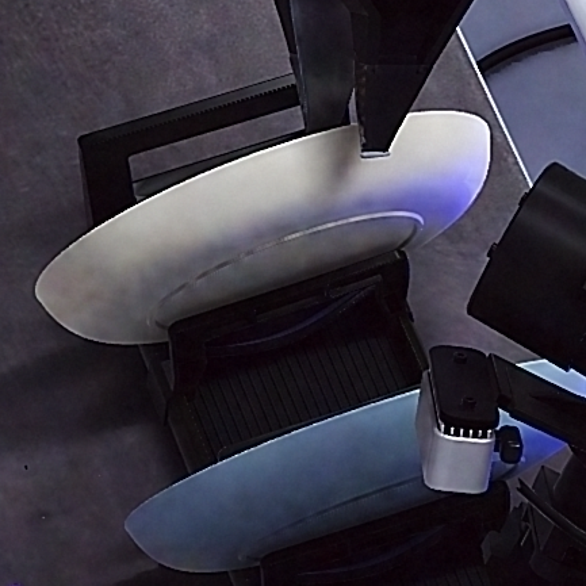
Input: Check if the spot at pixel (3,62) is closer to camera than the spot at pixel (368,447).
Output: No.
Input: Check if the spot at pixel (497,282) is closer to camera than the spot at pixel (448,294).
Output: Yes.
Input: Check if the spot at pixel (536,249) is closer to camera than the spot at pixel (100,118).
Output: Yes.
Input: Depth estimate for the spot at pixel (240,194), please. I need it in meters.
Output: 1.81
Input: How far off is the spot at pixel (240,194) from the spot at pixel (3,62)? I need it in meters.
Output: 0.30
